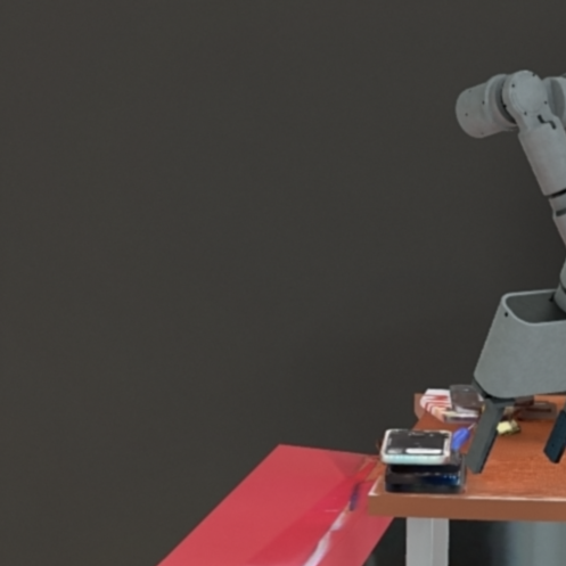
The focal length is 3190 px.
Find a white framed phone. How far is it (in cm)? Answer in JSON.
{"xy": [402, 446], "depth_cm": 332.1}
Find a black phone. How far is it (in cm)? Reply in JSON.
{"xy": [451, 478], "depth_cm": 326.0}
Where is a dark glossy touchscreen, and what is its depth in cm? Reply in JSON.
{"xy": [415, 489], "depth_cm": 326.6}
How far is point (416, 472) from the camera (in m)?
3.273
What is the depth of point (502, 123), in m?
3.716
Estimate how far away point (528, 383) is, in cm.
294.4
